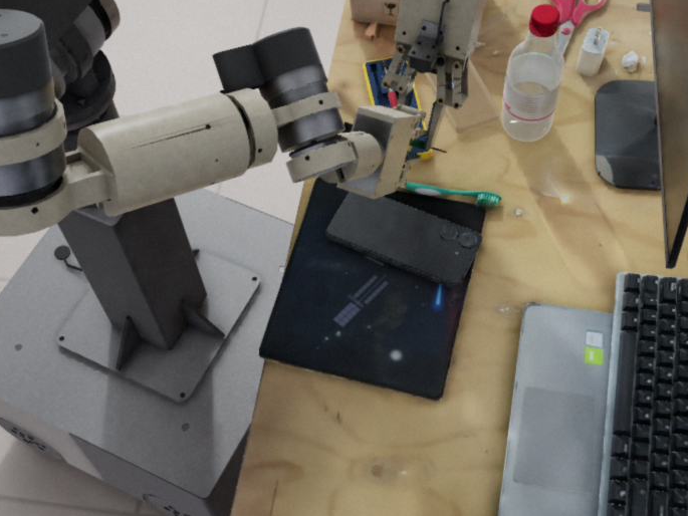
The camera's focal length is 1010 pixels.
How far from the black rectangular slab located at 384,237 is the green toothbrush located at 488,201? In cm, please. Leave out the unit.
13.5
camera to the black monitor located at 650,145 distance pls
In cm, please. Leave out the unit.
122.8
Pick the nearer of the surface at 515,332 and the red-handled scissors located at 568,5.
surface at 515,332
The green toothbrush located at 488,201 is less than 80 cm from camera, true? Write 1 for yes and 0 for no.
0
